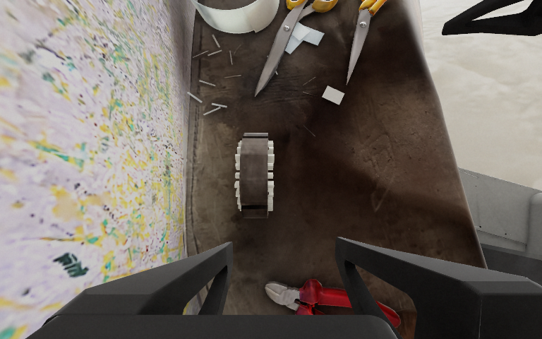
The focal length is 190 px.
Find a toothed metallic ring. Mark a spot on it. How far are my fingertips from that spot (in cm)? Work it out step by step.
Where the fingertips would meet: at (284, 249), depth: about 11.6 cm
Toothed metallic ring: at (252, 201), depth: about 18.0 cm
Ahead = object depth - fingertip depth = 18.0 - 11.6 = 6.4 cm
Right of the fingertips: about -2.6 cm
Down from the fingertips: about -1.8 cm
Distance = sqrt(ahead^2 + right^2 + down^2) = sqrt(6.4^2 + (-2.6)^2 + (-1.8)^2) = 7.1 cm
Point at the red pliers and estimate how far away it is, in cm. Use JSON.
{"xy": [315, 291], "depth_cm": 23.1}
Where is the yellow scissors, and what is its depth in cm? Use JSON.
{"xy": [287, 28], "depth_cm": 30.7}
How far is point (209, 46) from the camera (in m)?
0.312
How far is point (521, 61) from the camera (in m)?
0.849
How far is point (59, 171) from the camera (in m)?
0.112
